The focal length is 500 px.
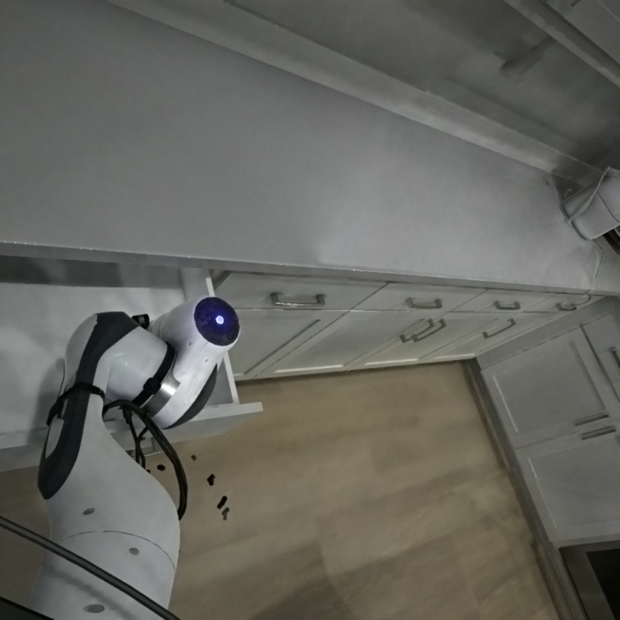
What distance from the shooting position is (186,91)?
1.079m

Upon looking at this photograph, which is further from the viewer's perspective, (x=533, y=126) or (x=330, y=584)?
(x=533, y=126)

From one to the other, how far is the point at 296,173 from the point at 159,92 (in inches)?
13.49

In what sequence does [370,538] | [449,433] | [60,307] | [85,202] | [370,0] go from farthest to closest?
1. [449,433]
2. [370,538]
3. [370,0]
4. [60,307]
5. [85,202]

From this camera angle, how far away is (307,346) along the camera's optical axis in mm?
1656

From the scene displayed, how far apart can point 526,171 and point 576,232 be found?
1.128 ft

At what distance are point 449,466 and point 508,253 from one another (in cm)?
120.7

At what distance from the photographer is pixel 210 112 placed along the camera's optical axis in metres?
1.094

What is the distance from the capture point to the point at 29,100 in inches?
32.91

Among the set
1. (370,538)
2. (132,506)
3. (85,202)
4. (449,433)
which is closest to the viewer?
(132,506)

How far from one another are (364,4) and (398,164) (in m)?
0.430

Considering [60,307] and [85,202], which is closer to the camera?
[85,202]

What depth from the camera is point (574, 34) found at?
1101 mm

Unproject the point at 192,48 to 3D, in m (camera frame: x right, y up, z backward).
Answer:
(-0.275, 0.614, -1.161)

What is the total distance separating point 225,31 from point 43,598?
1217 millimetres

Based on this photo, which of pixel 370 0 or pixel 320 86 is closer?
pixel 370 0

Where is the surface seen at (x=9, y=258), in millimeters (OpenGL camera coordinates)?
(-552, 94, -908)

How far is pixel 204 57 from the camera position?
1.171 meters

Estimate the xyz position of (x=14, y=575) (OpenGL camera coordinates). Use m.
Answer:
(-0.764, -0.686, -1.281)

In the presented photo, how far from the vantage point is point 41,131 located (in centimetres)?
82.3

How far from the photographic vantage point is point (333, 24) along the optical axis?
1.288 metres

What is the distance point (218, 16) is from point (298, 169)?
15.58 inches

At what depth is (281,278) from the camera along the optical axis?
111.0cm
